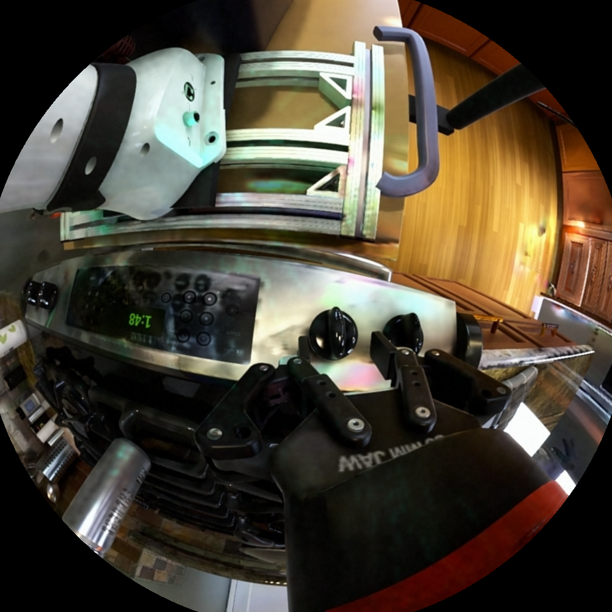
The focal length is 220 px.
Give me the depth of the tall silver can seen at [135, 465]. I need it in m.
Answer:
Roughly 0.15 meters from the viewpoint.
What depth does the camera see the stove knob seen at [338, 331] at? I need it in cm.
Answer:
I'd estimate 18 centimeters.
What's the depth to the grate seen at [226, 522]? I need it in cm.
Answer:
Depth: 26 centimeters.
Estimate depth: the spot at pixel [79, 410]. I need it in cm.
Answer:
The spot at pixel [79, 410] sits about 22 centimeters away.
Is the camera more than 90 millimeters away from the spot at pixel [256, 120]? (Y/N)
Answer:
Y
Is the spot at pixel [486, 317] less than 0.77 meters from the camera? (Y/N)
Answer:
Y
